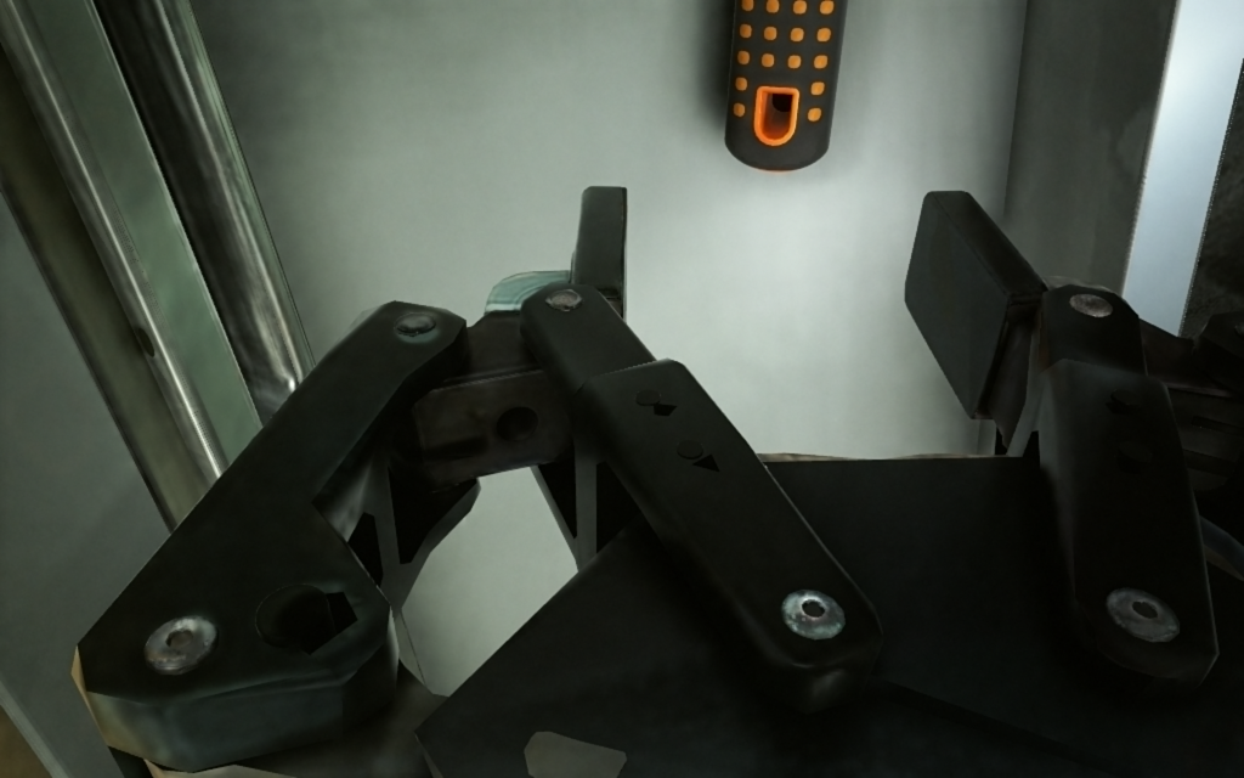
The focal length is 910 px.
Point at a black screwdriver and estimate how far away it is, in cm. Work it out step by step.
Location: (813, 34)
Edge pixels: (728, 79), (836, 88)
Span in the image = sqrt((836 - 728)^2 + (88 - 79)^2) = 108 px
Real span: about 2.7 cm
Depth = focal length * real span / span in the image = 910 * 2.7 / 108 = 22.8 cm
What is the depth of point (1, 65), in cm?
11.7
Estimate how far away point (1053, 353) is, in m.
0.108
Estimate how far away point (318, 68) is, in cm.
25.1
